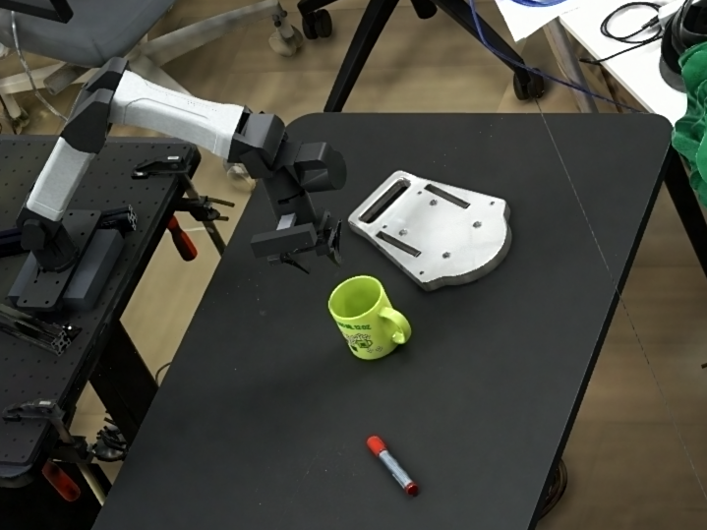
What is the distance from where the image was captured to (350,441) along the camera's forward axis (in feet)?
13.977

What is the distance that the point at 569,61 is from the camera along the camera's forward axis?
5220 mm

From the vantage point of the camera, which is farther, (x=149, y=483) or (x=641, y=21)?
(x=641, y=21)

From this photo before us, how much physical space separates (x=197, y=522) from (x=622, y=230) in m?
0.769

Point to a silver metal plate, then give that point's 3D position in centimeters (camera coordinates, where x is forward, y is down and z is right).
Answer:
(436,240), at (445.4, -3.8, 12.6)

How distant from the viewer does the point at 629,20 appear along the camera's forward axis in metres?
4.711

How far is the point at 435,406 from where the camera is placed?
4.247 meters

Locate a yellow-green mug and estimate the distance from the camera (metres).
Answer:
(362, 300), 4.381 metres

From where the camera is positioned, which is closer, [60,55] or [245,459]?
[245,459]

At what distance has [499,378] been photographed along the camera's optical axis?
424.1cm

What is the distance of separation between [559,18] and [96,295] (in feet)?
3.020

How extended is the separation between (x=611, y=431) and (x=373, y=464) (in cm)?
100.9

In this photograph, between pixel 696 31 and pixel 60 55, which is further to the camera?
pixel 60 55

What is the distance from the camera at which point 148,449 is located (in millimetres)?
4395

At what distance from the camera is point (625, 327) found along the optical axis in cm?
528.3

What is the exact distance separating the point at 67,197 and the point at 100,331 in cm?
22.7

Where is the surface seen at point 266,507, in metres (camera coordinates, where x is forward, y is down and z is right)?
(4.228, 0.352, -0.125)

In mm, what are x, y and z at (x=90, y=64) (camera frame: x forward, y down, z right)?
(5632, -388, -507)

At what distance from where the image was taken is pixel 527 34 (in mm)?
4794
